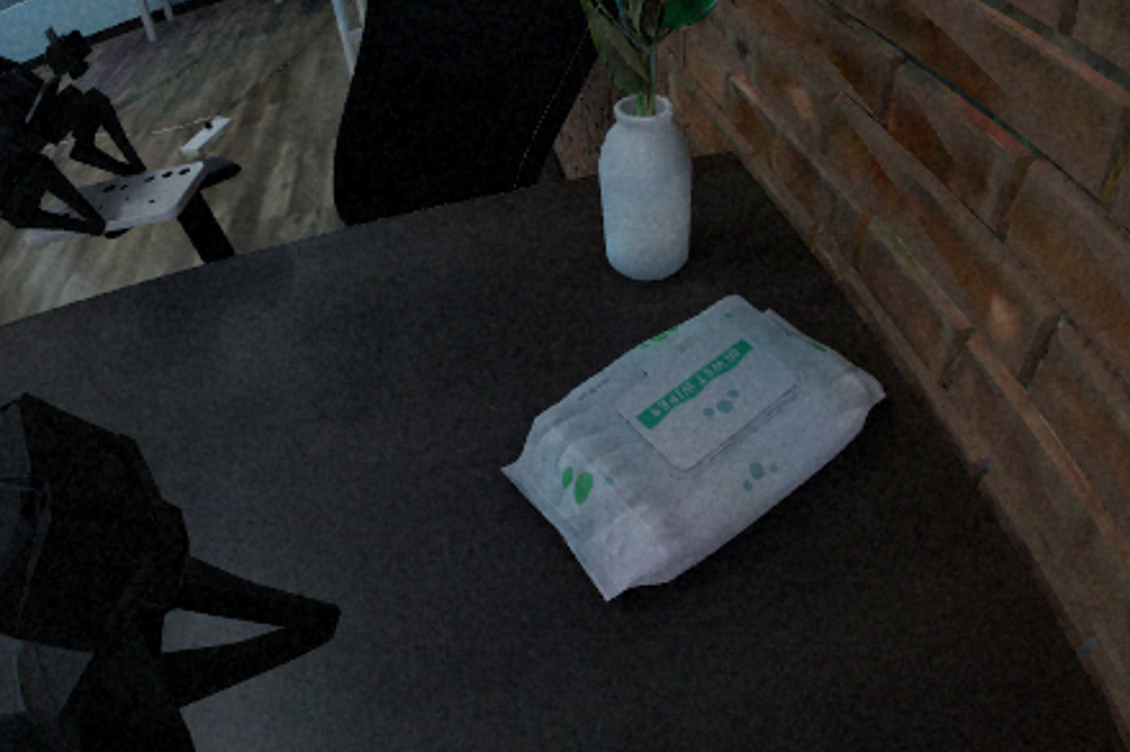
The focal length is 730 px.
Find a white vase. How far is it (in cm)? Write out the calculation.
Position in the image: (633, 229)
Endpoints: (600, 187), (690, 187)
Size in pixels = 690 - 600 = 90 px
Actual size ~ 6.1 cm
Depth = focal length * actual size / size in pixels = 730 * 6.1 / 90 = 49.5 cm
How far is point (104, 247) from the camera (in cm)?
201.7
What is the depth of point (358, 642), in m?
0.344
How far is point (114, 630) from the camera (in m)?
0.080
